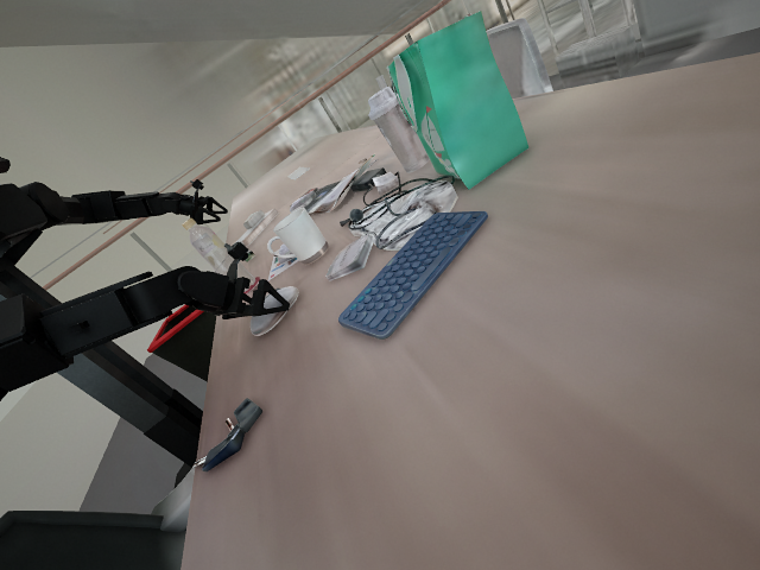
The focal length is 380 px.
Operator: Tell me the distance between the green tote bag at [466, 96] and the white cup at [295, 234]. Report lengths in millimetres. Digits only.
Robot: 445
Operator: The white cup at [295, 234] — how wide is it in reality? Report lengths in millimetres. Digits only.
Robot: 120
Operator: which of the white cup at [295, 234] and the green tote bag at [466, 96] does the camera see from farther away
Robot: white cup
